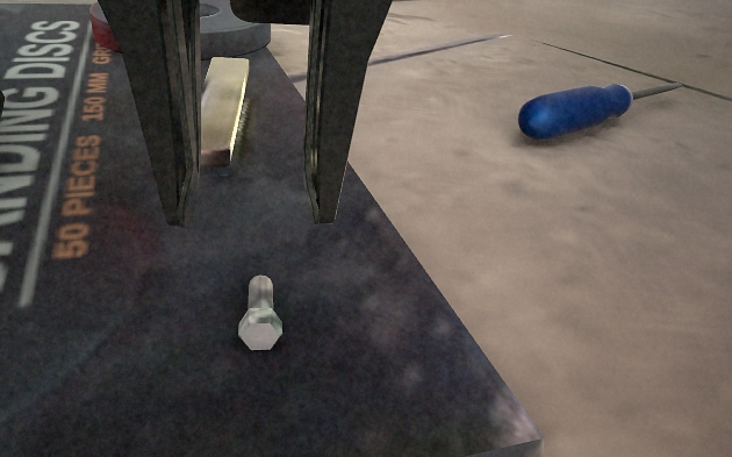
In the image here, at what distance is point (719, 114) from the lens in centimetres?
32.1

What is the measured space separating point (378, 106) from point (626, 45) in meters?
0.24

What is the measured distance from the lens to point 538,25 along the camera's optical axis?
0.46 meters

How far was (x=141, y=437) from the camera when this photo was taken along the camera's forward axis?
0.381 ft

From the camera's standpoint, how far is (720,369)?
15.4 cm

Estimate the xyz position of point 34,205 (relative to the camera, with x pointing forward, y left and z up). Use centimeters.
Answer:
(18.2, 10.0, 0.7)

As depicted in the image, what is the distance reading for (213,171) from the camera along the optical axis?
209 millimetres

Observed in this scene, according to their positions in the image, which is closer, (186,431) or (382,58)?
(186,431)

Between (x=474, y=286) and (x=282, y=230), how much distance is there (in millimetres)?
59

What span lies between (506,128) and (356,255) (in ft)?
0.45

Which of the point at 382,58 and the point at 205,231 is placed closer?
the point at 205,231

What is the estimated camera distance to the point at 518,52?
39.1cm

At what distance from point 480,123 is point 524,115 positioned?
2.6cm

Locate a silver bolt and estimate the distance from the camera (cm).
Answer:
(256, 322), 13.4 cm

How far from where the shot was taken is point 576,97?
0.27 m

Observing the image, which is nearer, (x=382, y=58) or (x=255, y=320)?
(x=255, y=320)

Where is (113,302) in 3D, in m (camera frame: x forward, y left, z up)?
(0.148, 0.062, -0.018)

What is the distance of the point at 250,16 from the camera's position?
0.685 ft
